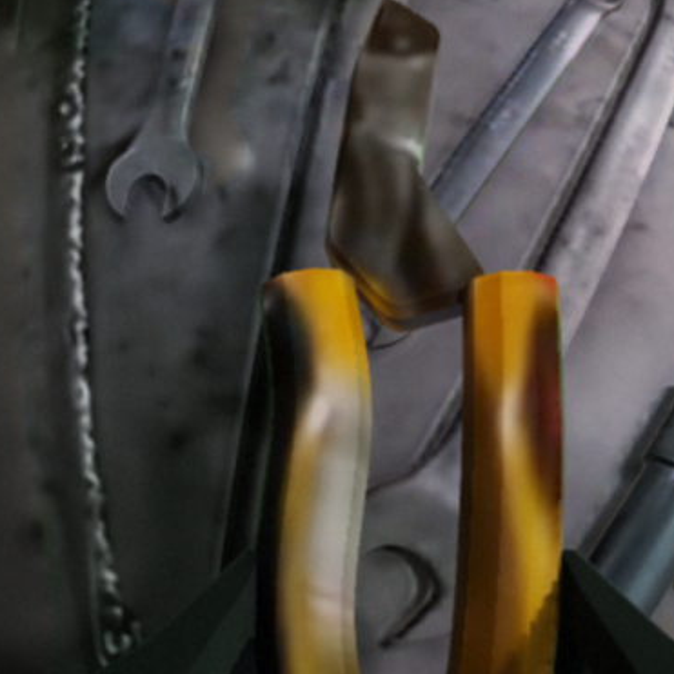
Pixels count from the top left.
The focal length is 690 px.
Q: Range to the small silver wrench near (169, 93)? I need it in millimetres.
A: Around 236 millimetres
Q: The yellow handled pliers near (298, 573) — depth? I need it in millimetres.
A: Around 101 millimetres
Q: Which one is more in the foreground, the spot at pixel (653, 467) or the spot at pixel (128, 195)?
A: The spot at pixel (653, 467)
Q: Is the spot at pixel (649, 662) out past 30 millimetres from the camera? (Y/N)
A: Y
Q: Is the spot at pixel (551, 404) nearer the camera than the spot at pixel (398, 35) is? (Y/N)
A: Y
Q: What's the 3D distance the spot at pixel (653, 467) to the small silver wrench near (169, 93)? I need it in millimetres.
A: Around 204 millimetres
